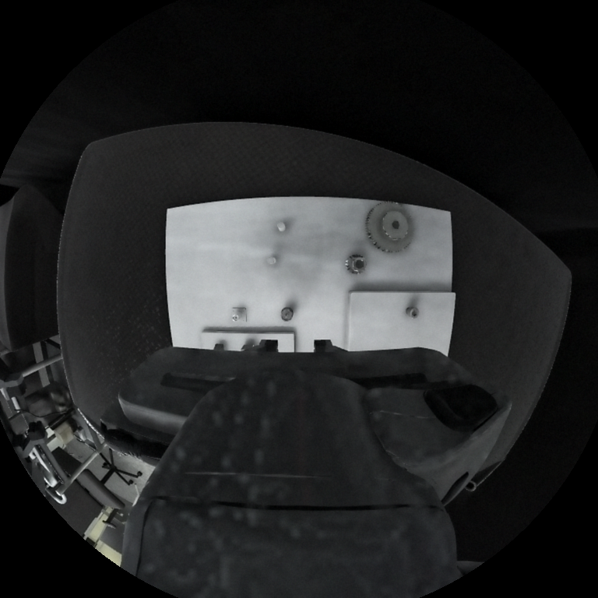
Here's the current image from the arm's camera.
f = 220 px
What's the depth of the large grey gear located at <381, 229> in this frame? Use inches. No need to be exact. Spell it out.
Nine inches

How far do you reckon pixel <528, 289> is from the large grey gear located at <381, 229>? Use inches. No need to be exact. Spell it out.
Fourteen inches

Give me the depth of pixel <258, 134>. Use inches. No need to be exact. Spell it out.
Nine inches

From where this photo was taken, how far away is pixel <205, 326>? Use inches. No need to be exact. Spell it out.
Ten inches

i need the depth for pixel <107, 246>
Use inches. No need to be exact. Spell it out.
Ten inches

